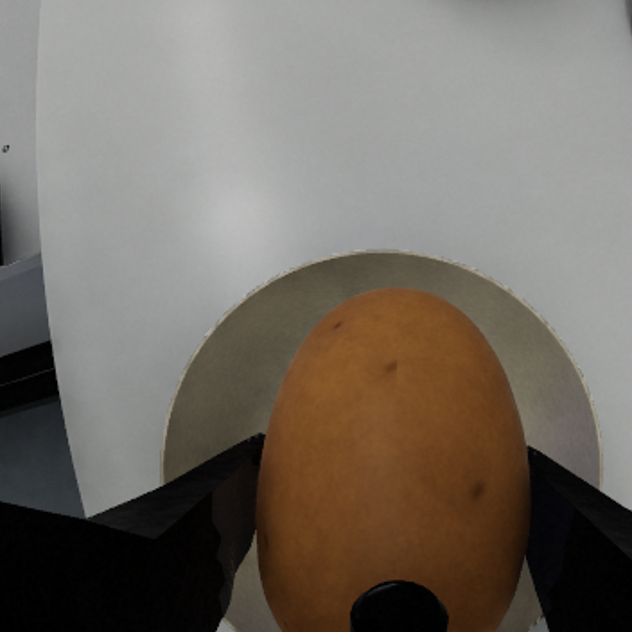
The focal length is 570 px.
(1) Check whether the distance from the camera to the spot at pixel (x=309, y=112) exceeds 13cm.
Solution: Yes.
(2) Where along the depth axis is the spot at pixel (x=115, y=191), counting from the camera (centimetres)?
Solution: 26.4
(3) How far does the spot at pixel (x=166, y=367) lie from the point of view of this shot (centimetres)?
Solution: 24.4
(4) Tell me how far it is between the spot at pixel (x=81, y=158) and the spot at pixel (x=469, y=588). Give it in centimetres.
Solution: 26.4
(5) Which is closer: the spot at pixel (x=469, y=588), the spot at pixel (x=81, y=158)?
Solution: spot at pixel (x=469, y=588)
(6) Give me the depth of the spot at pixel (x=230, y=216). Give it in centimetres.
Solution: 25.4
